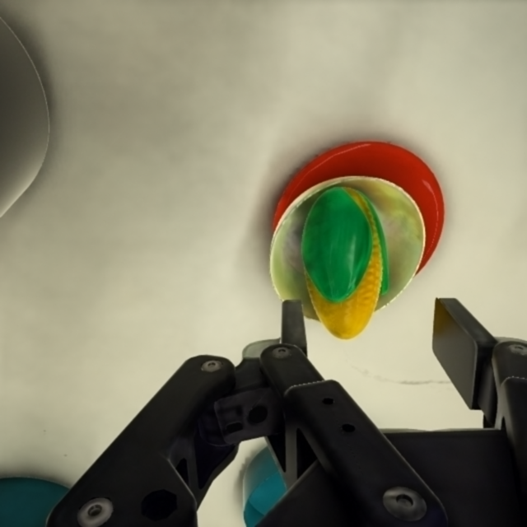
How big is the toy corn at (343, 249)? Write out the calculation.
Actual size ≈ 7.4 cm
Edges: (333, 187), (358, 335)
Size in the image = sqrt((358 - 333)^2 + (335 - 187)^2) = 150 px
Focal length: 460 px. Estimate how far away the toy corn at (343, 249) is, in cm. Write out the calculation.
Depth = focal length * actual size / size in the image = 460 * 7.4 / 150 = 22.7 cm
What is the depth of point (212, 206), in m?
0.253
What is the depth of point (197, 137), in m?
0.236
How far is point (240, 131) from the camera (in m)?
0.236
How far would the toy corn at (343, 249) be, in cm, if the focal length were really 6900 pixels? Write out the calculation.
Depth = focal length * actual size / size in the image = 6900 * 7.4 / 150 = 340.4 cm
